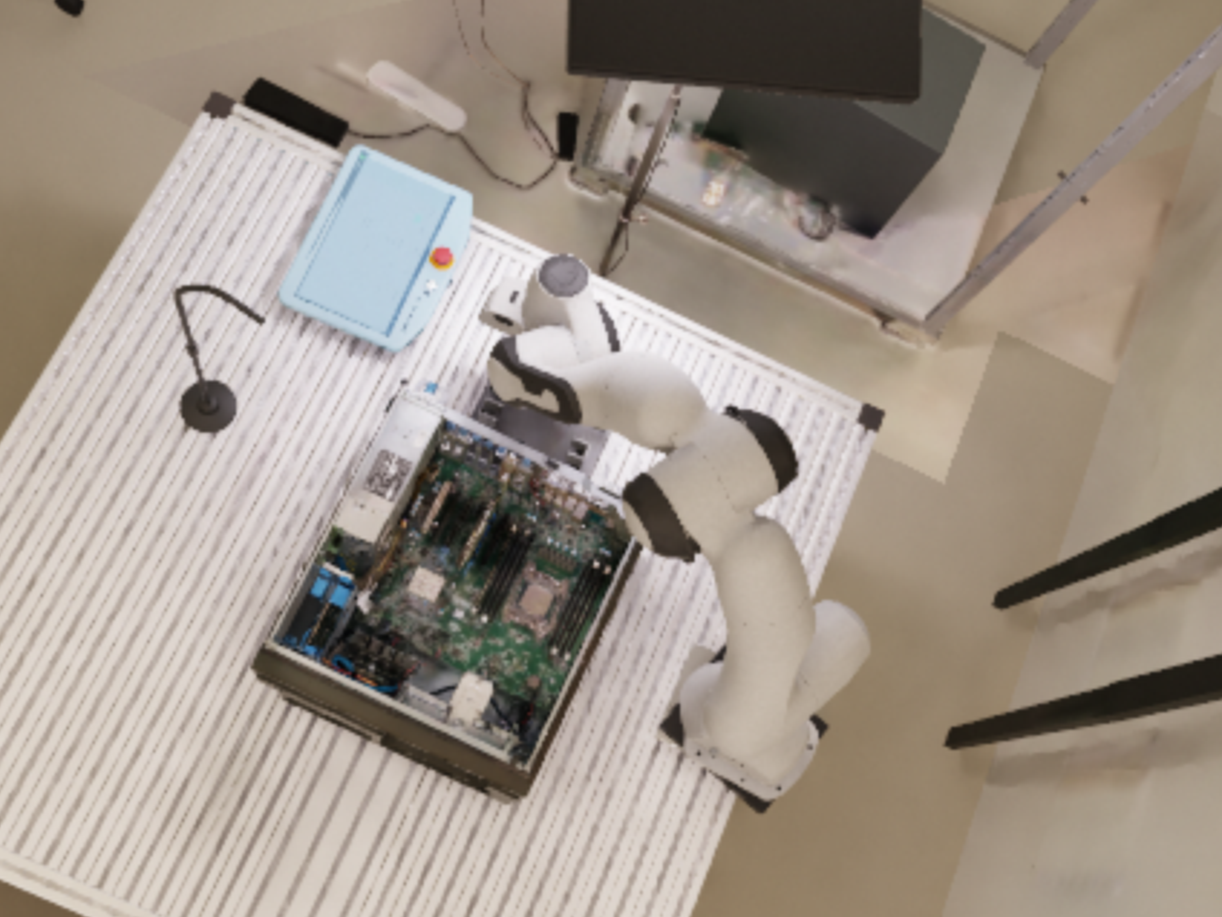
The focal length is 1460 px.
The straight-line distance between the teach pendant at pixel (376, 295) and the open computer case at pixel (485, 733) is 0.70 m.
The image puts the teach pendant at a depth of 2.27 m.
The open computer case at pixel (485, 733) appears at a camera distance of 2.07 m.
